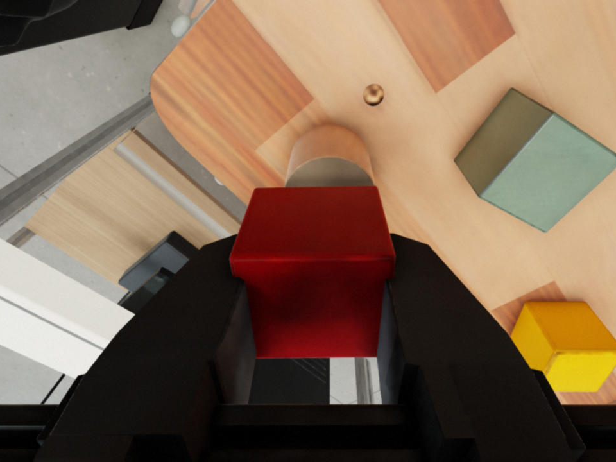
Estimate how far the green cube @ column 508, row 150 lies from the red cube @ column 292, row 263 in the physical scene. 3.1 in
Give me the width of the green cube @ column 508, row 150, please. 1.5 in
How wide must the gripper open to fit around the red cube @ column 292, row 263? 1.2 in
